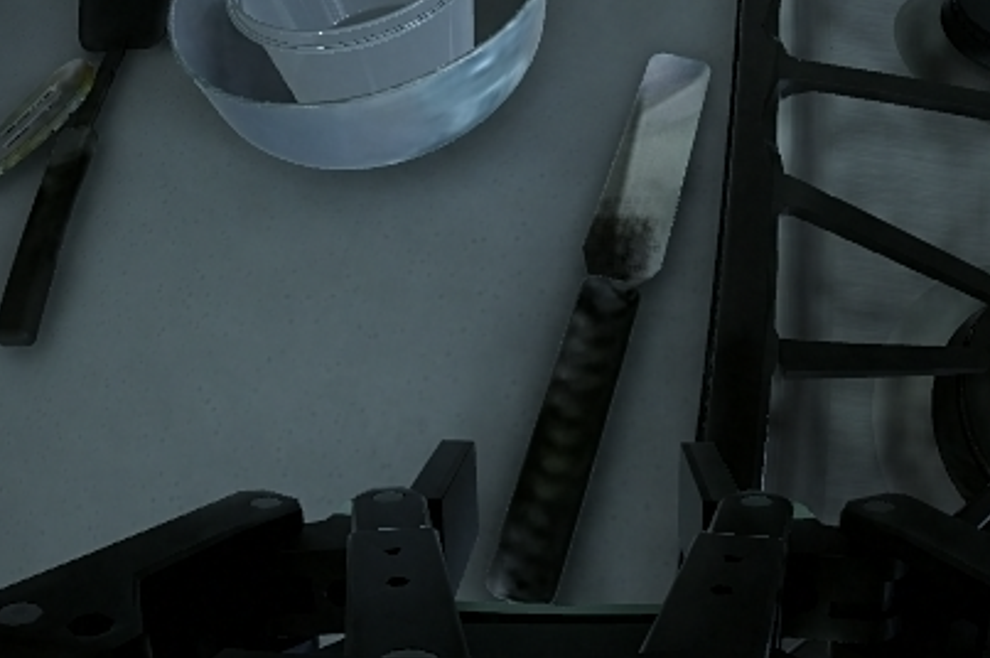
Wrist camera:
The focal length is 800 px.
<question>How far would the fingers have to move in a straight line to touch the knife at (578, 408)?
[1] 11cm [2] 24cm</question>
<answer>1</answer>
<question>How far should I advance the hand so its fingertips are level with the black spatula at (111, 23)?
[1] 152cm [2] 82cm [3] 44cm [4] 24cm</question>
<answer>4</answer>
<question>left/right + up/down from the tool axis to the black spatula
[1] right 28cm, down 17cm [2] left 28cm, up 17cm [3] right 28cm, up 17cm [4] left 28cm, down 17cm</question>
<answer>2</answer>
<question>how far ahead of the gripper tips is the slotted utensil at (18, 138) along its axis
[1] 19cm [2] 9cm</question>
<answer>1</answer>
<question>Calculate the end-effector-frame translation, excluding approach, that aligns the gripper with the slotted utensil.
[1] right 31cm, up 10cm [2] left 31cm, up 10cm [3] left 31cm, down 10cm [4] right 31cm, down 10cm</question>
<answer>2</answer>
<question>How far must the fingertips go to be at point (848, 313)?
[1] 12cm [2] 37cm [3] 21cm [4] 64cm</question>
<answer>3</answer>
<question>Determine whether the gripper is lined up with point (477, 163) to a tolerance of 4.5cm.
[1] Yes [2] No</question>
<answer>2</answer>
<question>tcp to point (477, 163) along the approach axis, how far
[1] 19cm [2] 41cm [3] 60cm [4] 28cm</question>
<answer>1</answer>
